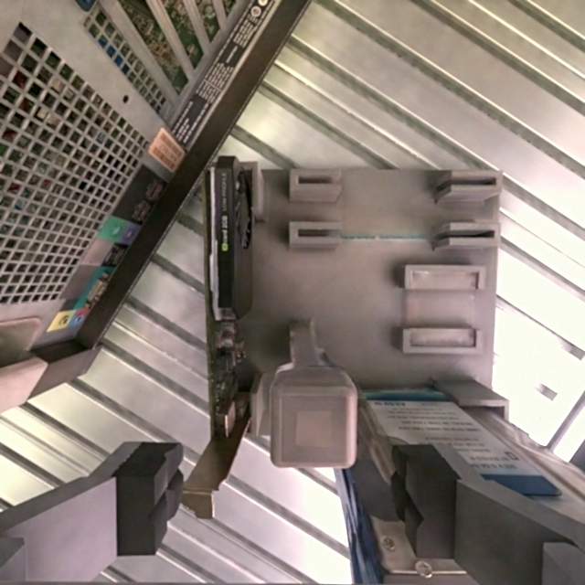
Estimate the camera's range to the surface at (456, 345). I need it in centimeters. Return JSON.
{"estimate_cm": 22.9}

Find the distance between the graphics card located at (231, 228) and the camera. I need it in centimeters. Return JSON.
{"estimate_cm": 16.3}

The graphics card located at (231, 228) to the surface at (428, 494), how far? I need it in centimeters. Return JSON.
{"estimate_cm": 13.9}

